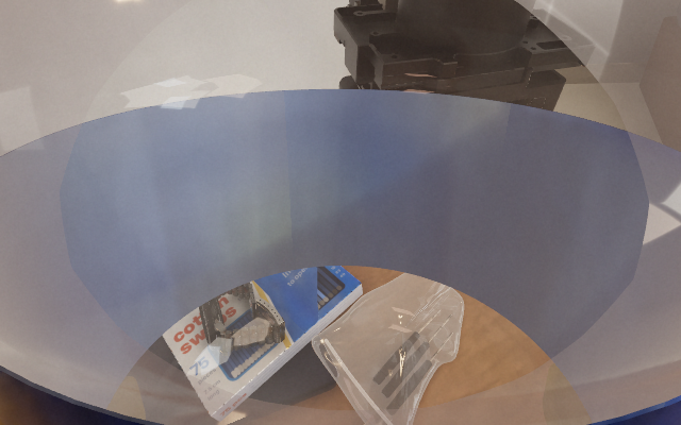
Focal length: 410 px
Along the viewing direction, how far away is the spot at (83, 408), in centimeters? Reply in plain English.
The depth is 1.9 cm.
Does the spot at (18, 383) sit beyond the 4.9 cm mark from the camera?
No
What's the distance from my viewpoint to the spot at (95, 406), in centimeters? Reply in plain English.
The camera is 1.9 cm from the spot at (95, 406).
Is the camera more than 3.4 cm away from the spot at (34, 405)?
No
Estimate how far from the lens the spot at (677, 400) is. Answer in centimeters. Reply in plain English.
2.0 cm.
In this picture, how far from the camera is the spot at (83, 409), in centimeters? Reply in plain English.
Estimated at 1.9 cm.
